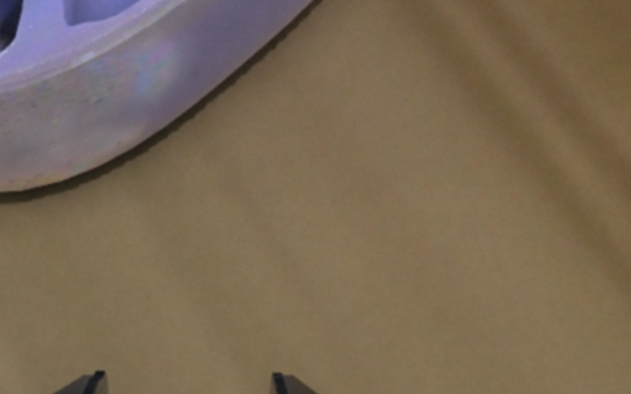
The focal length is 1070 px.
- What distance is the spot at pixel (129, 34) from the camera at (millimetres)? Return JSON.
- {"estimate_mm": 137}
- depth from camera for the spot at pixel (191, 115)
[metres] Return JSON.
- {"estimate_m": 0.179}
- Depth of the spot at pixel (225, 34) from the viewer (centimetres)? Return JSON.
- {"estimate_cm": 15.8}
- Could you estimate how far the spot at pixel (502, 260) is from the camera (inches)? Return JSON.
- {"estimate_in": 6.9}
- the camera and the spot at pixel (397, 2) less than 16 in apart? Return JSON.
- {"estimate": true}
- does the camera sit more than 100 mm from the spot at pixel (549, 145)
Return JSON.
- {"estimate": true}
